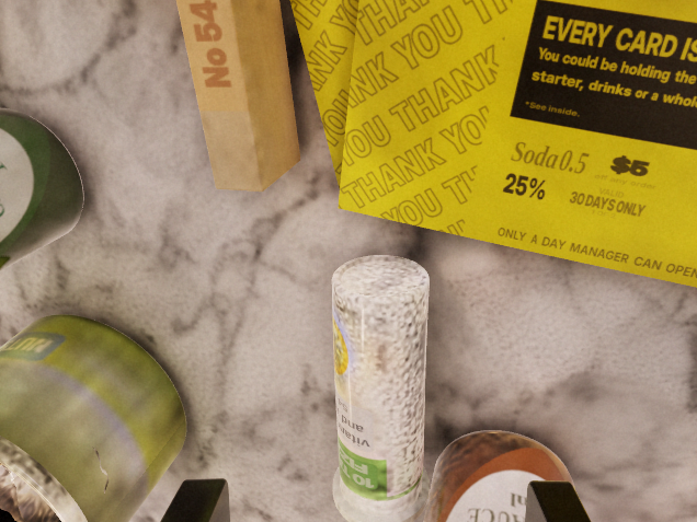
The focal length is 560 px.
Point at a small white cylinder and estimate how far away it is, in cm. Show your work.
Pixel: (365, 413)
Opposite edges: (380, 255), (380, 500)
Span in pixels = 500 - 255 = 245 px
Actual span ≈ 7.9 cm
Distance from the camera = focal length × actual span / span in pixels = 560 × 7.9 / 245 = 18.1 cm
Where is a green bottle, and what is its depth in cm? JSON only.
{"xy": [11, 175], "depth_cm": 16.9}
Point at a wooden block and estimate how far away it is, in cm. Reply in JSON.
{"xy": [249, 115], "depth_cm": 13.8}
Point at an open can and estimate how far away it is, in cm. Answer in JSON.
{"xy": [100, 436], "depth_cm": 19.4}
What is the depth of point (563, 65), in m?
0.13
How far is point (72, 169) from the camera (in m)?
0.19
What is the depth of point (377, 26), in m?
0.14
